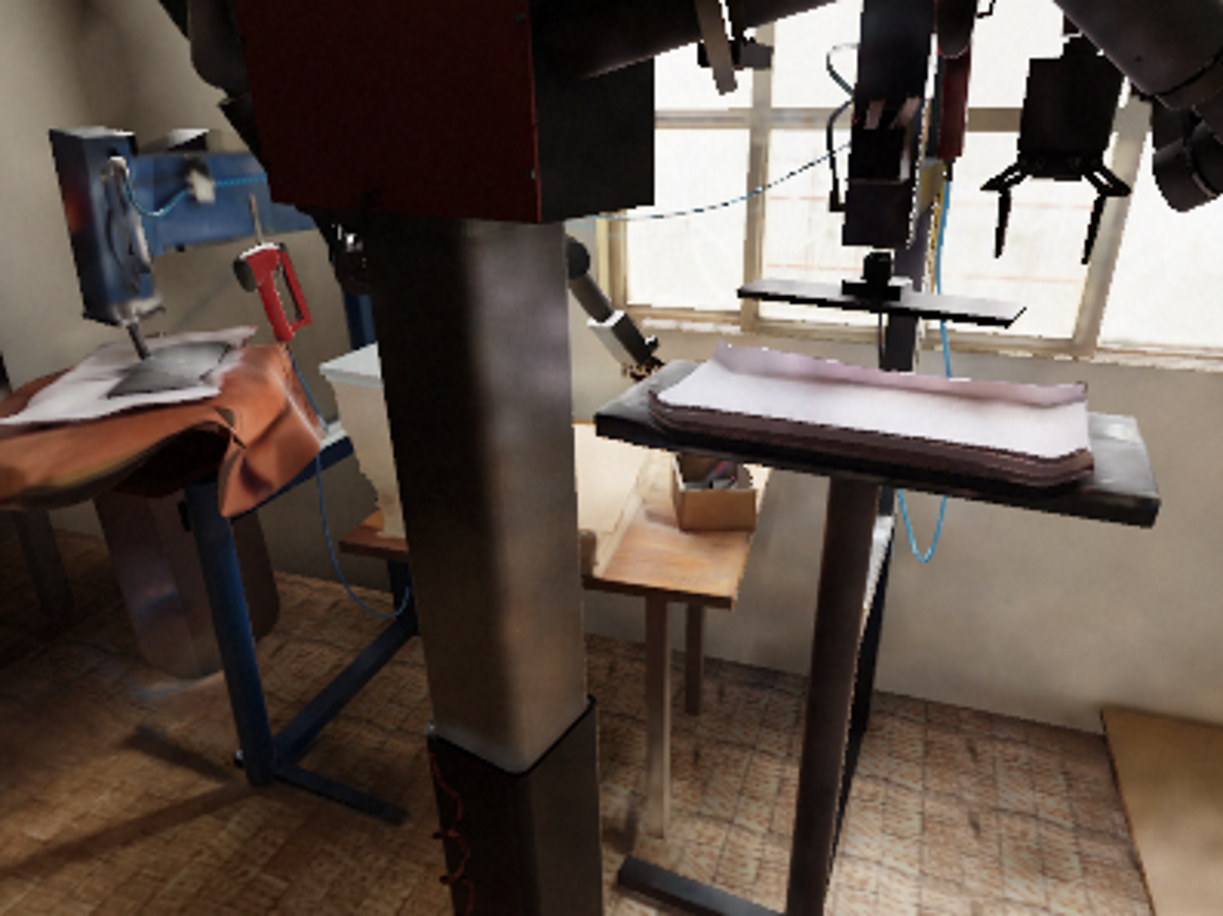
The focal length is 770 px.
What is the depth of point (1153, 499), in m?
0.823
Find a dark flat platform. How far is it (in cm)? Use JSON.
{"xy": [1113, 484], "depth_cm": 85.6}
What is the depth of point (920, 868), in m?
1.630
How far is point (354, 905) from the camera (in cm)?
155.3
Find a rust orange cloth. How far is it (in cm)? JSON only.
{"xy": [253, 391], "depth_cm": 134.3}
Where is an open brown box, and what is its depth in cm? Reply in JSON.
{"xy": [732, 502], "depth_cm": 140.6}
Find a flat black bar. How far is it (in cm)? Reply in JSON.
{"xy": [861, 293], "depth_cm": 98.1}
